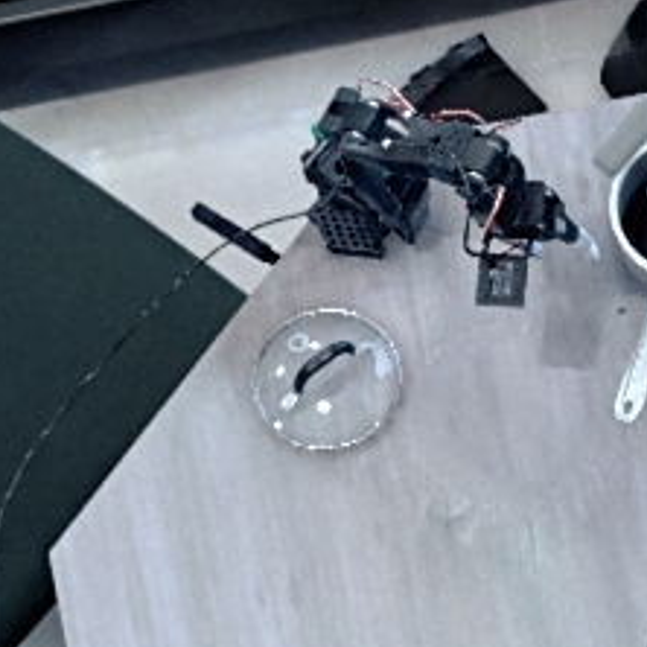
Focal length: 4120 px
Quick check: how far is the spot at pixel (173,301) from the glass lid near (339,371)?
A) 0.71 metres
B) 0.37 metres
B) 0.37 metres
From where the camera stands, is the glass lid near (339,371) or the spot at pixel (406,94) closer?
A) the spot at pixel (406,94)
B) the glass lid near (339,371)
B) the glass lid near (339,371)
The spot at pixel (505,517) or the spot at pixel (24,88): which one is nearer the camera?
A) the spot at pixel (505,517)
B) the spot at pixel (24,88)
A) the spot at pixel (505,517)
